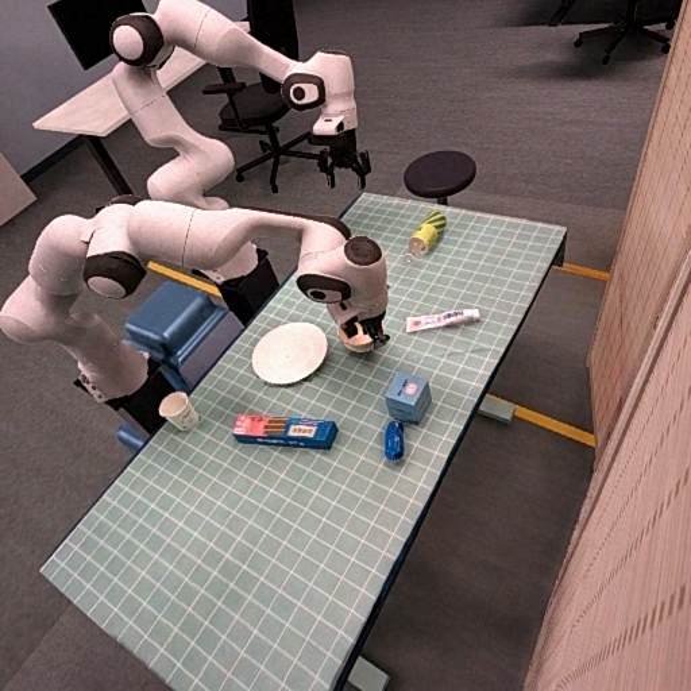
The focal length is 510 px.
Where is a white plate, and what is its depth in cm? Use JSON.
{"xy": [273, 354], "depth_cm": 137.0}
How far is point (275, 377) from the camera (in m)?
1.307
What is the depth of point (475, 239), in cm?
148.9
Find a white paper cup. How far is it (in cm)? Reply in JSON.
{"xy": [176, 405], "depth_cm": 128.2}
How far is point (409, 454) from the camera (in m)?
1.097
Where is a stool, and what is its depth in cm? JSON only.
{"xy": [428, 181], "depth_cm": 221.8}
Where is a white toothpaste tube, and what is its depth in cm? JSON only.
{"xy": [439, 321], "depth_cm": 129.9}
